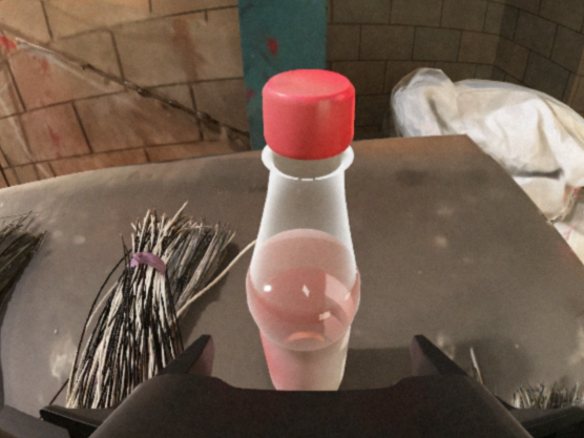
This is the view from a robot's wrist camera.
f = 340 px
camera depth of the clear bottle near (314, 241) (m): 0.114
est. distance pixel (581, 201) to the clear bottle near (314, 241) (m): 0.836
pixel (300, 36) camera depth (m): 0.519
lens-to-pixel (258, 56) distance (m): 0.538
camera range to pixel (581, 201) (m): 0.608
